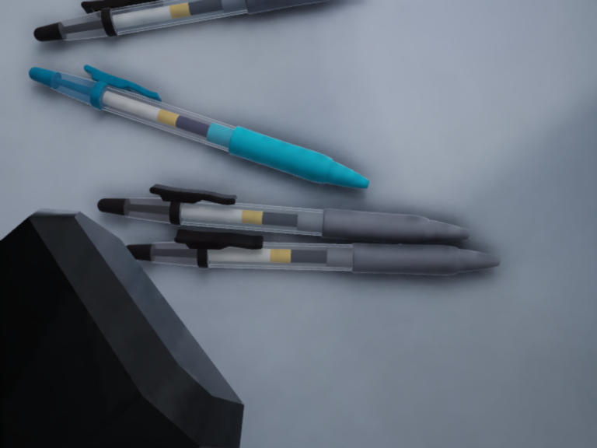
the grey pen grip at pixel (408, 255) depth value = 201 mm.
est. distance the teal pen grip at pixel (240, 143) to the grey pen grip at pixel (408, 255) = 79 mm.
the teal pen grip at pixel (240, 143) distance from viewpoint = 209 mm.
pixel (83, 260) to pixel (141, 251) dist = 110 mm.
